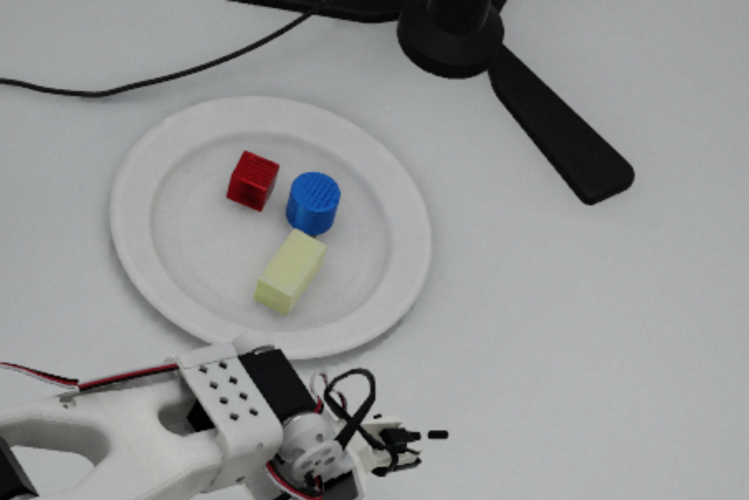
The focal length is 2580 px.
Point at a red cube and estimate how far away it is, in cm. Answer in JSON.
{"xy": [250, 181], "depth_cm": 134.9}
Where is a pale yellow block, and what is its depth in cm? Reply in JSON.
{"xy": [298, 257], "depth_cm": 133.0}
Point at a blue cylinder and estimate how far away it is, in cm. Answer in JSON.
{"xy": [313, 217], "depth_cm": 135.0}
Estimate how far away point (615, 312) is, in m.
1.379
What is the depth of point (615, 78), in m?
1.470
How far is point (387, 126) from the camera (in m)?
1.418
